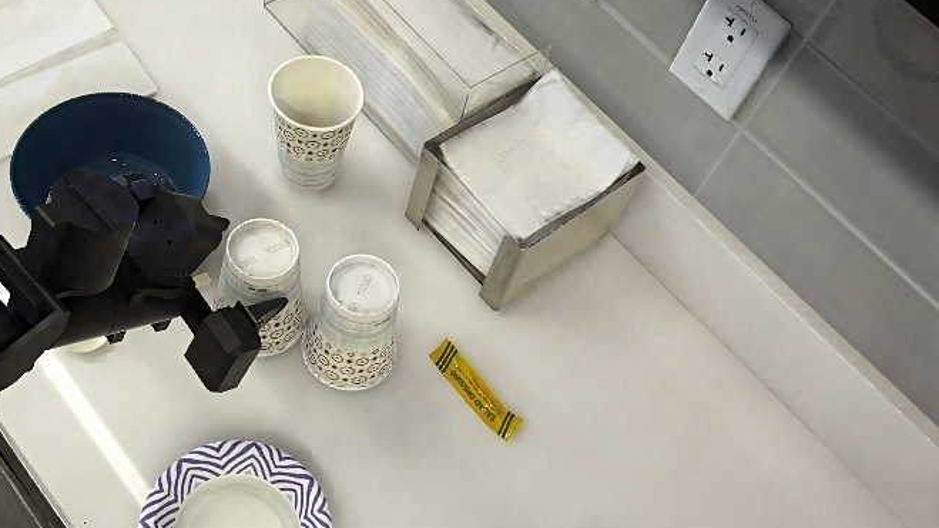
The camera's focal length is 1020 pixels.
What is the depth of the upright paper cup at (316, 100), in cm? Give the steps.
True span ≈ 12.9 cm
Edge pixels: (310, 55), (329, 184)
Apparent span = sqrt((329 - 310)^2 + (184 - 55)^2) = 130 px
Depth = focal length * true span / apparent span = 1020 * 12.9 / 130 = 101.2 cm
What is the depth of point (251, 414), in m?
0.893
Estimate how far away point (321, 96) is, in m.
0.990
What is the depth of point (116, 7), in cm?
110.0
